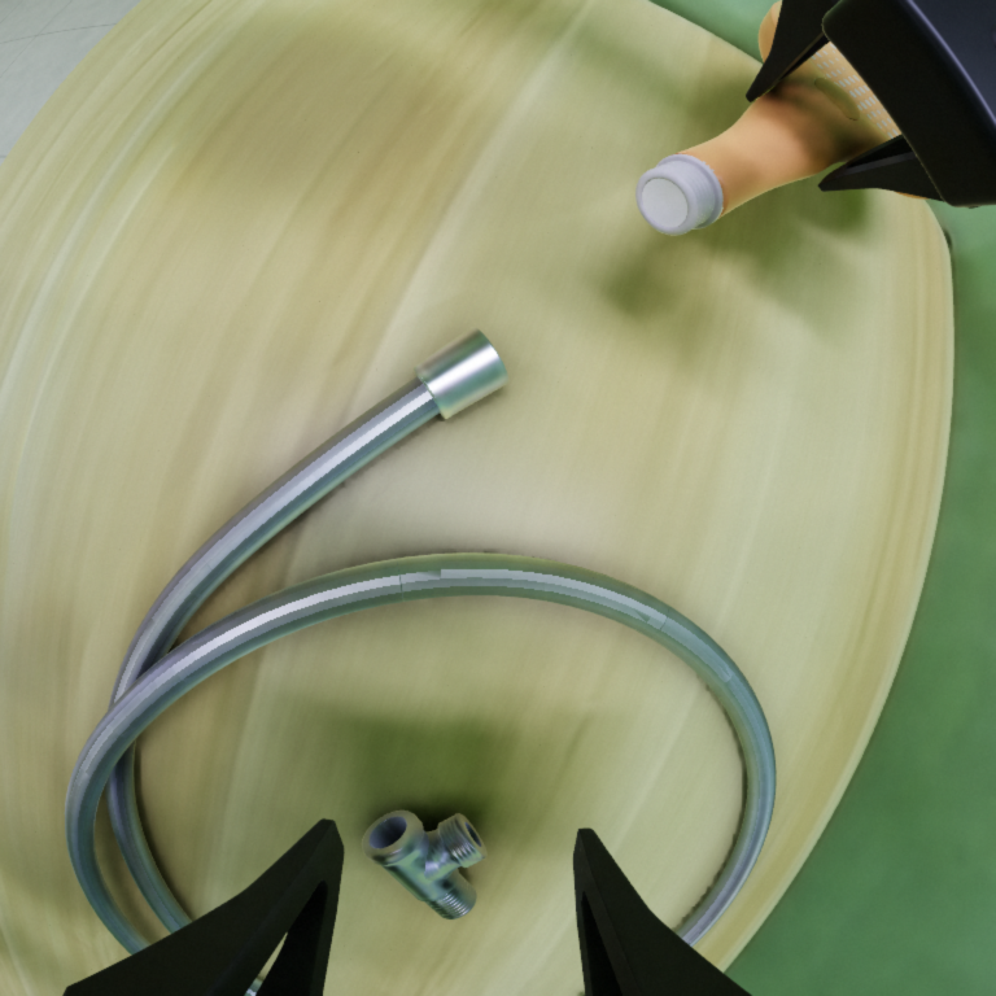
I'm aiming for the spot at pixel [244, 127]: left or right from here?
left
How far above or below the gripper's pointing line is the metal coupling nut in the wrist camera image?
up 104 mm
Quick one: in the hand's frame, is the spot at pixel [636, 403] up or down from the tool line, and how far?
up 88 mm
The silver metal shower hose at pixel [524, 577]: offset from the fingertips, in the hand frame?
right 19 mm, then up 33 mm, then forward 80 mm
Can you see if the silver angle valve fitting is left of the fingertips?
yes
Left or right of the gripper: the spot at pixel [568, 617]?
right
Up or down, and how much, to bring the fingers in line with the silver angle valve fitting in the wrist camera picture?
down 70 mm
